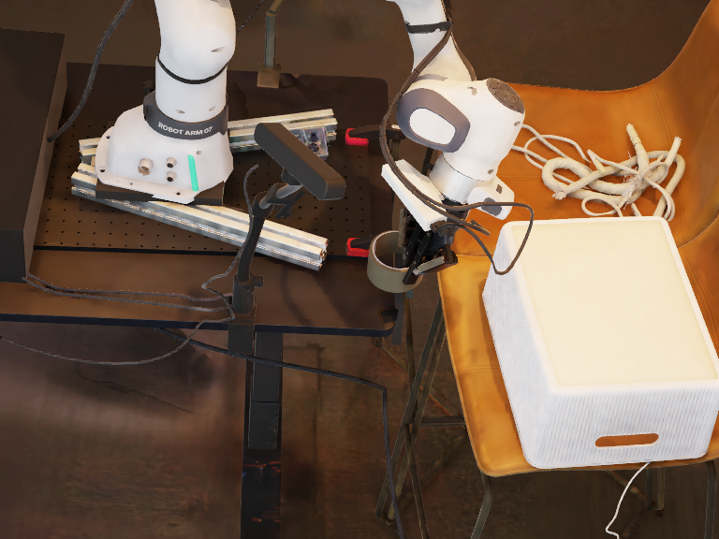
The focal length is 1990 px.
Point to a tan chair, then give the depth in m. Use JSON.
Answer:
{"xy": [462, 306], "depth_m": 3.218}

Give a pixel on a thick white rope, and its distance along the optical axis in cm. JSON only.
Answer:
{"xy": [551, 164], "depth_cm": 347.3}

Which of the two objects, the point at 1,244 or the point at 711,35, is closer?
the point at 1,244

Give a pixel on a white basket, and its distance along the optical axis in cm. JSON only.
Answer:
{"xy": [640, 369], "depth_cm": 293.2}

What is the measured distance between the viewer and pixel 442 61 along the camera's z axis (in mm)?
2964

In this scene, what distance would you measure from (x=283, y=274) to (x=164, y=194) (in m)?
0.230

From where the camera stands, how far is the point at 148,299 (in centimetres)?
311.5

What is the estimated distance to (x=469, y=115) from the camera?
2881mm

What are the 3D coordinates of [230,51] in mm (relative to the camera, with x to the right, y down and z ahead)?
(-190, -322, 2944)

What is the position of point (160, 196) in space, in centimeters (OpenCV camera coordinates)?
(-31.8, -11.6, 318.6)

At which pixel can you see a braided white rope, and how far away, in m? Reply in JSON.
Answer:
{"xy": [596, 173], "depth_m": 3.446}

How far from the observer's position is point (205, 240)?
3.201 metres

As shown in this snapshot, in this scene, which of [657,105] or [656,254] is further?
[657,105]

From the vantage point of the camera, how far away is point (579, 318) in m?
2.989

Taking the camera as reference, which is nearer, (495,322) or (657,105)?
(495,322)

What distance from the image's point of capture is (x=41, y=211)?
3.220 m

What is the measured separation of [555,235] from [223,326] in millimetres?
538

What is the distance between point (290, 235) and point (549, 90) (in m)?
0.681

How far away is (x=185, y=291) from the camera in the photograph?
3.134 m

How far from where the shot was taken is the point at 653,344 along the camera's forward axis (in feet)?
9.736

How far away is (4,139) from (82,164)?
141 millimetres
